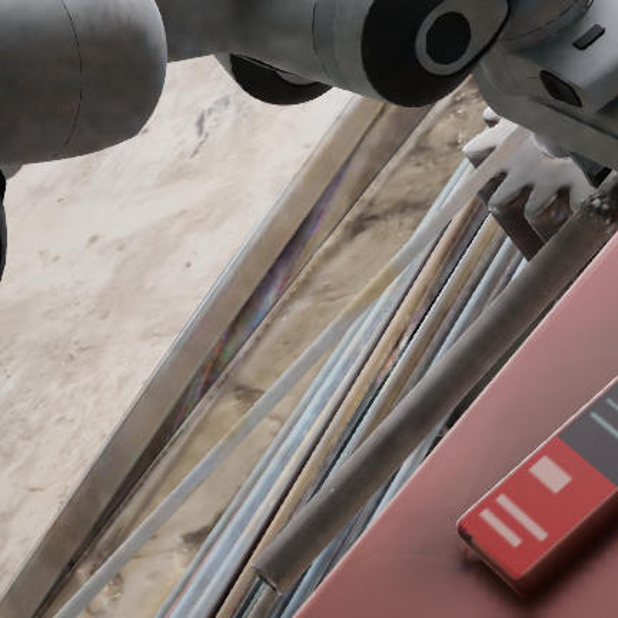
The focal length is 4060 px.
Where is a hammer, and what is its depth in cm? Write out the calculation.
Position in the image: (454, 369)
Edge pixels: (432, 368), (463, 397)
Size in the image = √((463 − 432)² + (397 − 368)²) = 42 px
Real size ≈ 2.7 cm
Distance = focal length × real size / size in the image = 4060 × 2.7 / 42 = 261.0 cm
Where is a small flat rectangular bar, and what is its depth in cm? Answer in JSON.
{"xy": [560, 509], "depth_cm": 187.7}
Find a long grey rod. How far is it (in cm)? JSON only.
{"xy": [175, 502], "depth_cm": 273.5}
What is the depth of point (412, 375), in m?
2.91
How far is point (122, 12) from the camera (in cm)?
223.9
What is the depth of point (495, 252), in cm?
296.3
